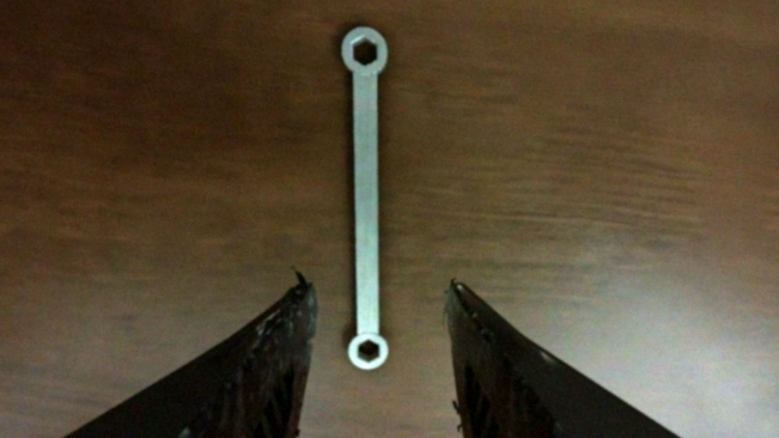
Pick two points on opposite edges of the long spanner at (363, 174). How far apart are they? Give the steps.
Real size: about 17.2 cm
Edge pixels: (363, 27), (365, 368)
Apparent size = sqrt((365 - 363)^2 + (368 - 27)^2) = 341 px
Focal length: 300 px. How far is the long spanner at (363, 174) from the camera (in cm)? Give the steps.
Depth = focal length * real size / apparent size = 300 * 17.2 / 341 = 15.1 cm
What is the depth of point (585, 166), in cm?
16.2
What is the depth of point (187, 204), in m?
0.152
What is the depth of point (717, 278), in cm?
17.6
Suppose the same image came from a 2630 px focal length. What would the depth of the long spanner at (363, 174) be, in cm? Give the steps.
Depth = focal length * real size / apparent size = 2630 * 17.2 / 341 = 132.7 cm
